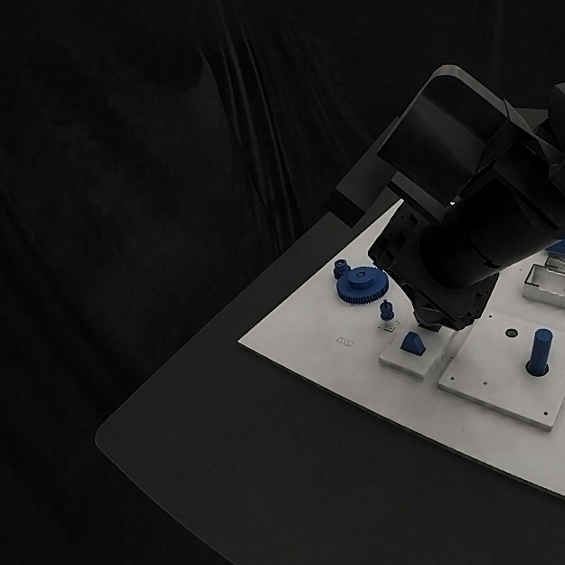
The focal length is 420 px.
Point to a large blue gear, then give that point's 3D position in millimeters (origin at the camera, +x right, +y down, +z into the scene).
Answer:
(345, 290), at (74, 10, 482)

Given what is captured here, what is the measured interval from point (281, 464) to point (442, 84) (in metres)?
0.309

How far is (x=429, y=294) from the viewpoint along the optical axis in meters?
0.292

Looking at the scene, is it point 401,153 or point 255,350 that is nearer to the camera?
point 401,153

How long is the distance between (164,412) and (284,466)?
15.5 centimetres

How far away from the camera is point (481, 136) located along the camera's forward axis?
0.194m

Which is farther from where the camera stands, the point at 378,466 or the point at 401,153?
the point at 378,466

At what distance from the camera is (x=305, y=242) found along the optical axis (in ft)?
2.072

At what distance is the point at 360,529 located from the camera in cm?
26.8

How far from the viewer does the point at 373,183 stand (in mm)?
263

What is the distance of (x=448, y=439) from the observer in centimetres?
30.2

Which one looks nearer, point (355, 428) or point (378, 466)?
point (378, 466)

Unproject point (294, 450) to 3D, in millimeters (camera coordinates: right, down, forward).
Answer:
(10, 147, 344)

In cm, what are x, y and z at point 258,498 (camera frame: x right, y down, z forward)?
(-2.1, 17.8, 31.2)

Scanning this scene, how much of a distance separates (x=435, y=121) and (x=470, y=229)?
0.074 meters

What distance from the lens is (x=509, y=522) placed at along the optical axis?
234mm

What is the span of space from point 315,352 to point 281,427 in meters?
0.092

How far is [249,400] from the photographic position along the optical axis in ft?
1.331
